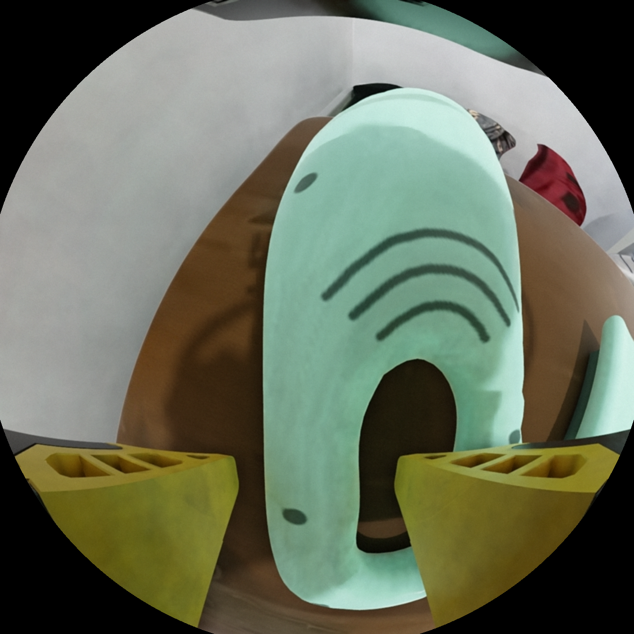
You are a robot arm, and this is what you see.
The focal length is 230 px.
The z-distance from the camera to pixel 386,177 is 1.6 inches.
Of pixel 208,423 and pixel 380,312, the one farther from the camera is pixel 208,423.
Measured in 3D, the distance from pixel 135,410 to pixel 386,177 is 5.8 inches.
Judging by eye, pixel 392,497 is 2.9 inches from the camera.
Seen from the camera, pixel 135,410 lies at a depth of 3.5 inches.
Seen from the camera, pixel 184,273 lies further off than pixel 440,274 by about 2.9 inches.
A straight line from pixel 392,497 to pixel 380,312 would be 3.4 inches long.
